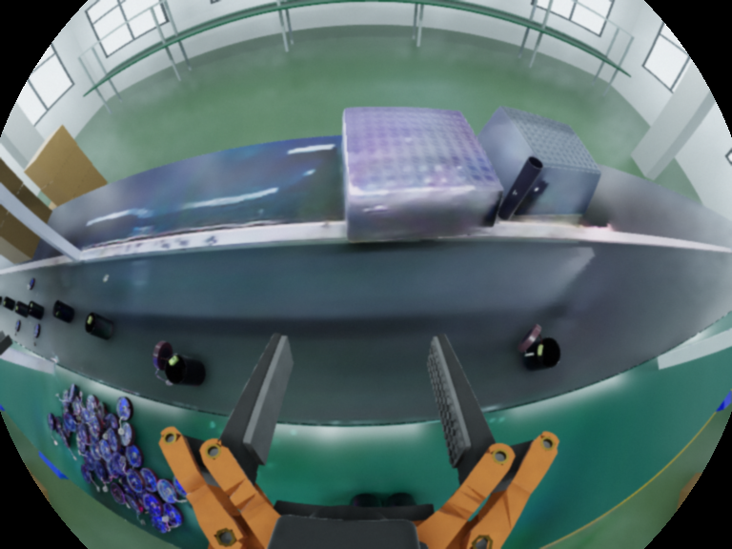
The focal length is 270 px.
- estimated depth of the pale purple box at (418, 188): 49 cm
- depth of the black cylinder at (106, 327): 48 cm
- point (524, 287) camera distance: 55 cm
- point (383, 303) depth (from camera): 54 cm
- point (611, 389) distance from viewpoint: 42 cm
- the black cylinder at (106, 327) distance from the pale purple box at (418, 188): 86 cm
